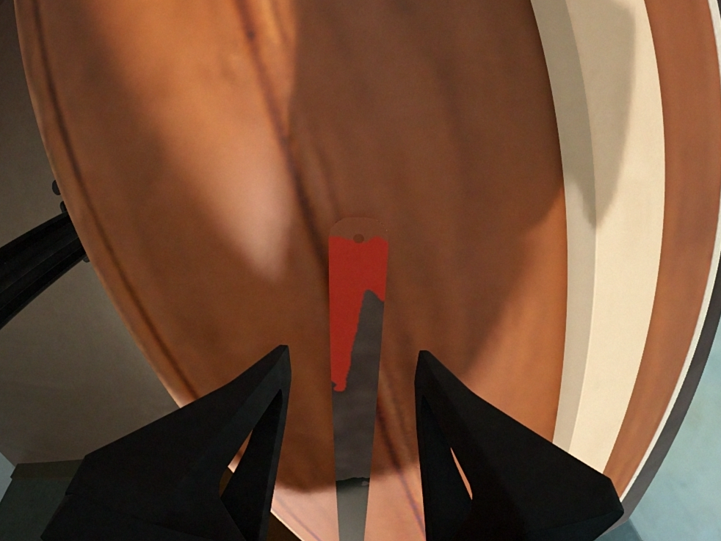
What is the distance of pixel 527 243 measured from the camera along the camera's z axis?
129 mm

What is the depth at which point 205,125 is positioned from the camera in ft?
0.361

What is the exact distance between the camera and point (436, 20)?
0.095 metres

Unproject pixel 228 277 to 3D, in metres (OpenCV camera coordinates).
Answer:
(-0.052, 0.003, 0.136)

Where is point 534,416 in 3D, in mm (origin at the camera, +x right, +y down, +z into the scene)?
(97, 82, 174)

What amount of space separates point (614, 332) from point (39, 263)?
2.294ft

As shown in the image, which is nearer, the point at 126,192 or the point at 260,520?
the point at 260,520

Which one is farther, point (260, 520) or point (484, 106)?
point (484, 106)

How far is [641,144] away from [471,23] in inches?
2.70

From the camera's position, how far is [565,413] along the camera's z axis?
159 mm

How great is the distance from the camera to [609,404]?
141 mm

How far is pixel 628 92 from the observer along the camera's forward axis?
8.1 centimetres

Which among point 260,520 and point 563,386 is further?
point 563,386

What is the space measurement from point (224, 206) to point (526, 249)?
115mm

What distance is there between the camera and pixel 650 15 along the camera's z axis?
0.083m

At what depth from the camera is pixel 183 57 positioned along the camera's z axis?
0.099 metres

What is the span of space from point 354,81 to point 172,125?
0.066 meters

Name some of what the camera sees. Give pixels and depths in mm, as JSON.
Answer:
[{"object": "long cream strip", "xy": [602, 56], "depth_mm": 77}]
